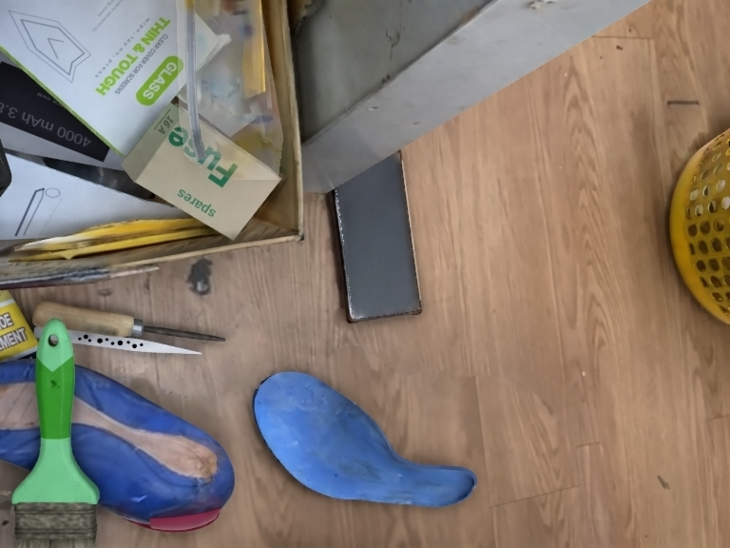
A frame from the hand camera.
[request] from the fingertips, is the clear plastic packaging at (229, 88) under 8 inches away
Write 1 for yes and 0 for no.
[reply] 0
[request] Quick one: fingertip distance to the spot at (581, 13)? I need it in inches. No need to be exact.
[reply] Roughly 12 inches
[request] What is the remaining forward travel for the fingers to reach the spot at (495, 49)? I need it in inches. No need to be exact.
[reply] Roughly 12 inches
